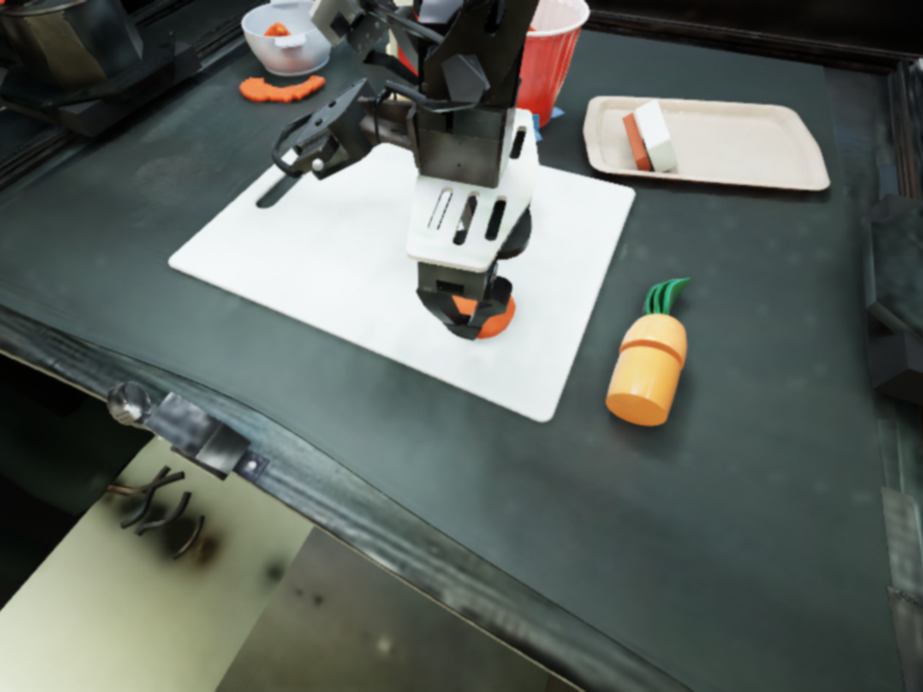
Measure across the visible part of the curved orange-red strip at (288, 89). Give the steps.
Actual size ≈ 9.9 cm
Edge pixels: (240, 90), (316, 89)
Size in the image = √((316 - 240)² + (90 - 89)²) = 76 px
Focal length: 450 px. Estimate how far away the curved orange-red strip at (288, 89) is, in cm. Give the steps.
Distance = focal length · actual size / size in the image = 450 · 9.9 / 76 = 58.6 cm
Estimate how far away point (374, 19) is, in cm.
31.0
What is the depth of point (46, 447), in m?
0.883
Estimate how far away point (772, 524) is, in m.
0.268
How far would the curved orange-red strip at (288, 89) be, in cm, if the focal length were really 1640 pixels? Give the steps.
Distance = focal length · actual size / size in the image = 1640 · 9.9 / 76 = 213.6 cm
